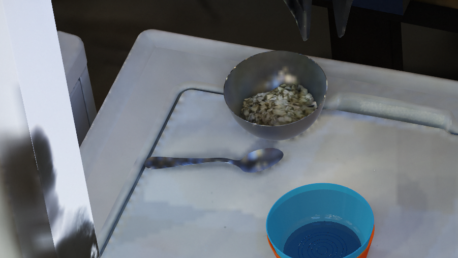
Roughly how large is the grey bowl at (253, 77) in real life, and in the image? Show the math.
Real span ≈ 12.5 cm
Edge pixels: (232, 116), (323, 71)
Span in pixels = √((323 - 232)² + (116 - 71)²) = 102 px
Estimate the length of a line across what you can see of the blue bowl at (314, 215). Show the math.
Real span ≈ 11.9 cm
Edge pixels: (265, 226), (373, 226)
Span in pixels = 373 - 265 = 108 px
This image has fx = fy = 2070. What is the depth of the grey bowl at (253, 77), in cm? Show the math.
Depth = focal length · real span / span in pixels = 2070 · 12.5 / 102 = 253.7 cm
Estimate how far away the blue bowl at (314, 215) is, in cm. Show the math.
Depth = focal length · real span / span in pixels = 2070 · 11.9 / 108 = 228.1 cm
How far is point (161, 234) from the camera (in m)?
2.372
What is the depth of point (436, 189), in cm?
237.5
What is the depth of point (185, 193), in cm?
241.1
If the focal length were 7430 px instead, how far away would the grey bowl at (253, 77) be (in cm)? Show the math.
Depth = focal length · real span / span in pixels = 7430 · 12.5 / 102 = 910.5 cm
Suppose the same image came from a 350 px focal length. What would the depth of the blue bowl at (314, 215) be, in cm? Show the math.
Depth = focal length · real span / span in pixels = 350 · 11.9 / 108 = 38.6 cm
